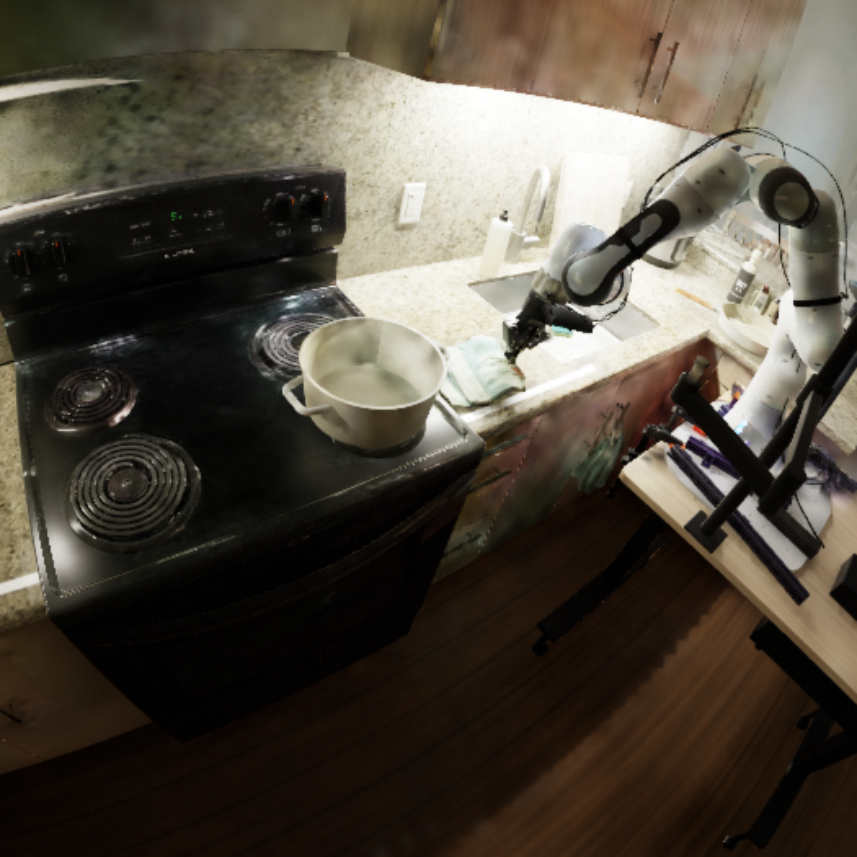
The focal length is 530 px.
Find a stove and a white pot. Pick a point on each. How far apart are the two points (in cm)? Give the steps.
Stove: pixel (237, 449), depth ≈ 81.5 cm
White pot: pixel (394, 379), depth ≈ 100.1 cm
Difference in the image plane ≈ 26.8 cm
Depth difference = 100.1 − 81.5 = 18.6 cm
Total distance = √(difference in the image plane² + depth difference²) = √(26.8² + 18.6²) = 32.6 cm
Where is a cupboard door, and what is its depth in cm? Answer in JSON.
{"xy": [750, 48], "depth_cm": 126.9}
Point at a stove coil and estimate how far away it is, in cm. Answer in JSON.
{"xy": [128, 490], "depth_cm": 68.6}
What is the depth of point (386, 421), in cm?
80.5
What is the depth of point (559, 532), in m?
1.964
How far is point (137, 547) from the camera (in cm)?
63.2
